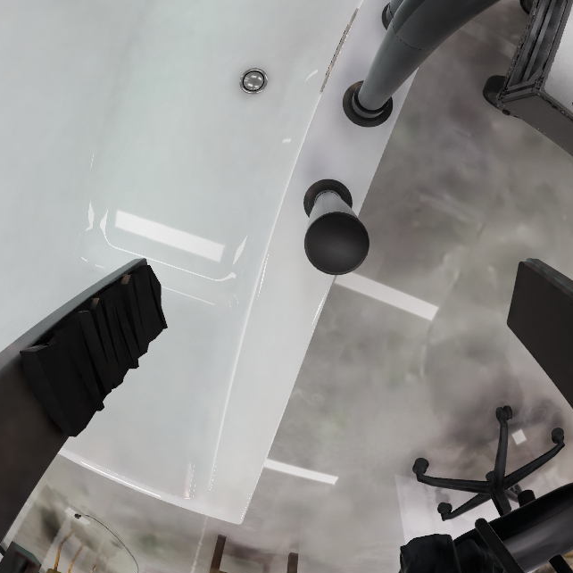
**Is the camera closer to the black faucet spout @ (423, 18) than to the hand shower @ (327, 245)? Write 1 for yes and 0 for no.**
1

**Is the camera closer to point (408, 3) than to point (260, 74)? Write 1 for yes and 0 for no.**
1

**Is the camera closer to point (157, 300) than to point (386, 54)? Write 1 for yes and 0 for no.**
1

